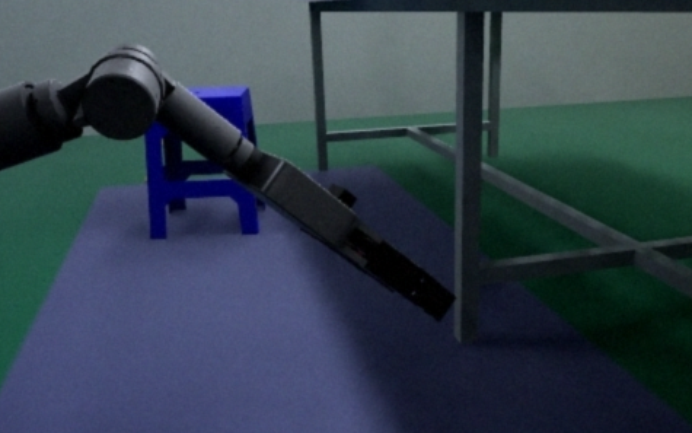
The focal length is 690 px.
Which of these two is further from the camera: pixel column 79, row 324, pixel column 128, row 96?
=> pixel column 79, row 324
So which is further, pixel column 162, row 273 or pixel column 370, row 213?
=> pixel column 370, row 213
Estimate the real-world distance between pixel column 79, row 324 and pixel column 289, row 223. In metres, please. No need to be exact.
=> 0.9 m
What's the range from the camera to pixel column 289, row 223, in metres? No need to be exact.
=> 2.4 m
How far apart are pixel column 248, row 280 and pixel column 370, row 213 in real space, point to point, in metres? No need to be exact.
=> 0.7 m
